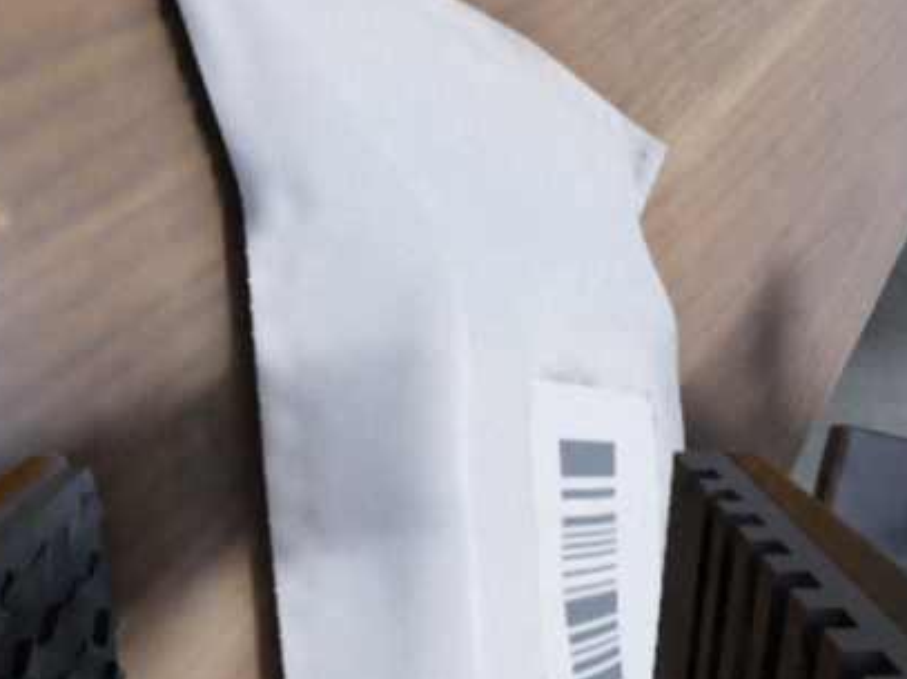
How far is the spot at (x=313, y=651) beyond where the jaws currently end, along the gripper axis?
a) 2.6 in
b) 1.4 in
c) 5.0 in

b

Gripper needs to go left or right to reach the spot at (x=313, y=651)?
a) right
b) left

b

